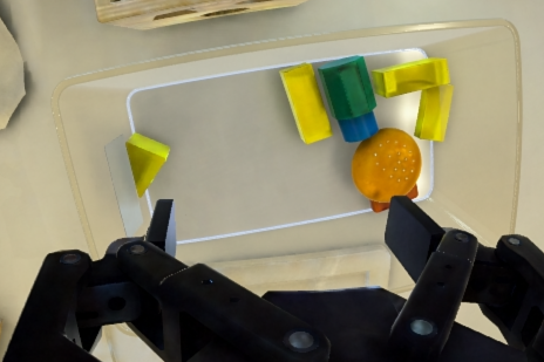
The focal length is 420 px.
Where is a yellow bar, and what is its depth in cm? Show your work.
Pixel: (296, 87)
Opposite edges: (294, 65), (318, 140)
Size in the image = √((318 - 294)² + (140 - 65)²) = 79 px
Real size ≈ 6.7 cm
Depth = focal length × real size / size in the image = 420 × 6.7 / 79 = 35.6 cm
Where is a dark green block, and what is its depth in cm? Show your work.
Pixel: (344, 82)
Opposite edges: (339, 59), (356, 116)
Size in the image = √((356 - 339)² + (116 - 59)²) = 59 px
Real size ≈ 5.0 cm
Depth = focal length × real size / size in the image = 420 × 5.0 / 59 = 35.6 cm
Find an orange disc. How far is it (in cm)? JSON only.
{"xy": [373, 165], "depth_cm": 34.8}
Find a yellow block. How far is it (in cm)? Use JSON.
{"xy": [410, 77], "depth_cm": 33.5}
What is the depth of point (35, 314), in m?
0.08
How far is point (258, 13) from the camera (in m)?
0.35
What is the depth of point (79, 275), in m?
0.10
